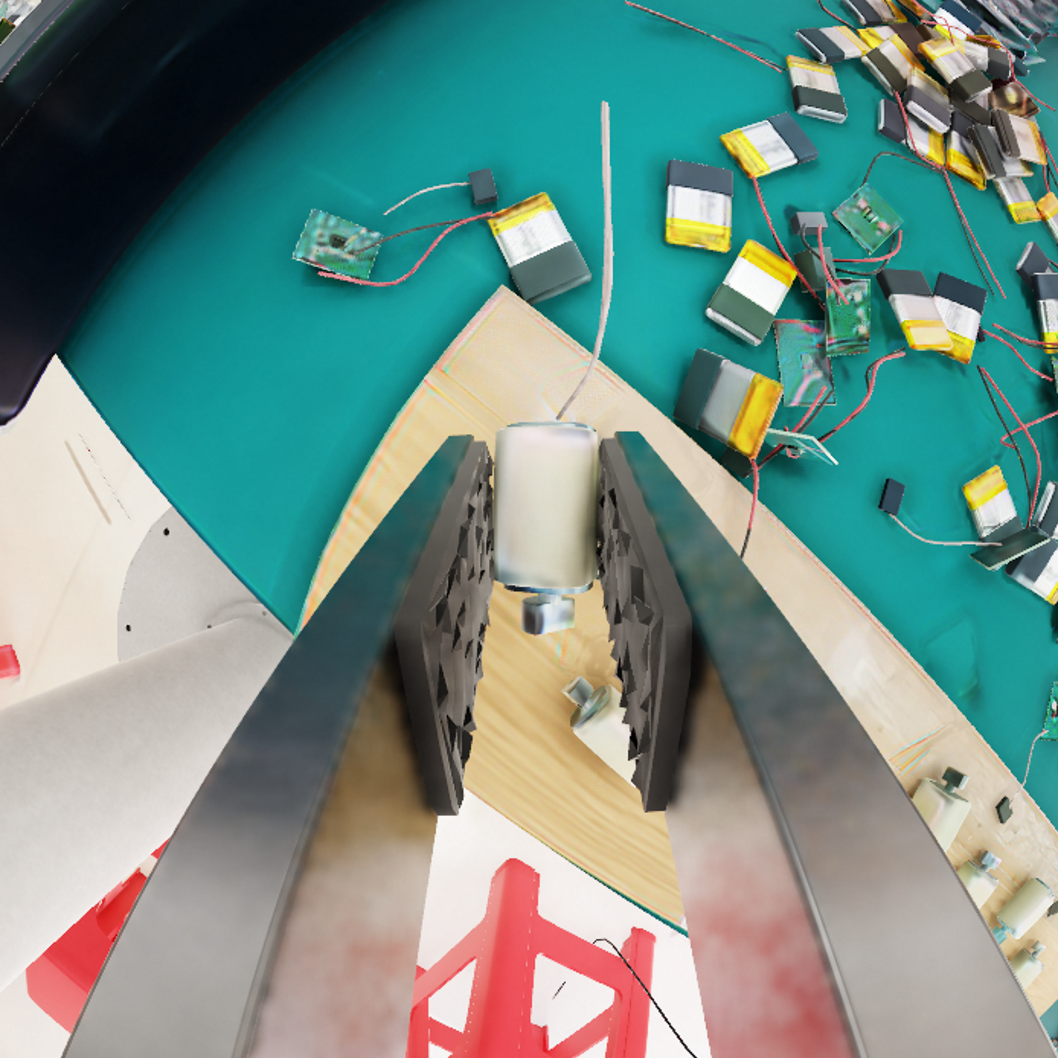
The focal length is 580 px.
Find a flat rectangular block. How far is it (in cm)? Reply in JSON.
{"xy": [525, 240], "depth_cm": 15.3}
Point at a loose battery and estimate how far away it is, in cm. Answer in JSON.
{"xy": [781, 137], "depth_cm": 15.2}
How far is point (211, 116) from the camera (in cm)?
13.1
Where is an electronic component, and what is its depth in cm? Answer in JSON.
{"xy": [740, 421], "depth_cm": 14.3}
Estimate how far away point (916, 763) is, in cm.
16.3
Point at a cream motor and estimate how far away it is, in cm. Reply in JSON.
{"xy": [558, 458], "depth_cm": 8.3}
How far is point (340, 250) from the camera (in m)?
0.148
